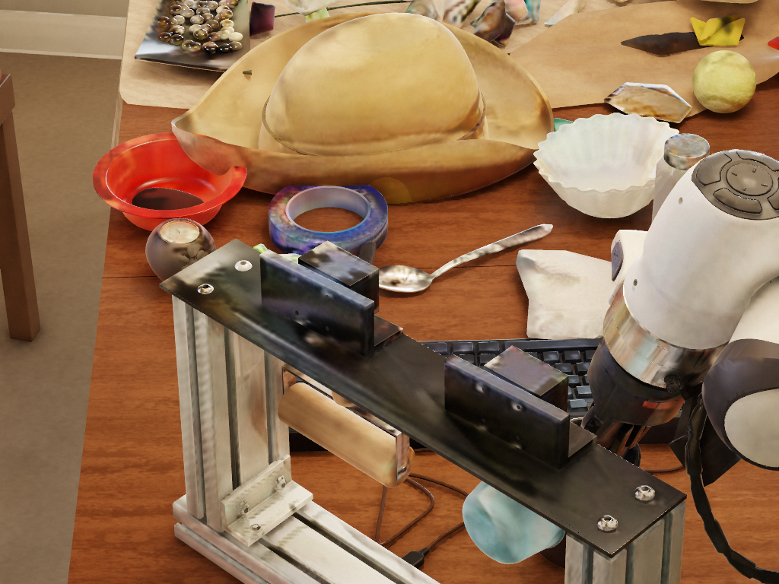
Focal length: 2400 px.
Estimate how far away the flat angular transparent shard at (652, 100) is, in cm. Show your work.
Actual size ≈ 8.5 cm
Endpoints: (611, 92), (692, 108)
Size in pixels = √((692 - 611)² + (108 - 92)²) = 83 px
Distance from the camera = focal length · actual size / size in pixels = 2400 · 8.5 / 83 = 245.8 cm
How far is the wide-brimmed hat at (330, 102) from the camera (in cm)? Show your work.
Actual size ≈ 35.9 cm
Endpoints: (207, 91), (553, 123)
Size in pixels = √((553 - 207)² + (123 - 91)²) = 347 px
Distance from the camera = focal length · actual size / size in pixels = 2400 · 35.9 / 347 = 248.3 cm
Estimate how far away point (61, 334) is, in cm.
351.0
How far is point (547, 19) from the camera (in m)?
2.623
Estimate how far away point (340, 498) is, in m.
2.001
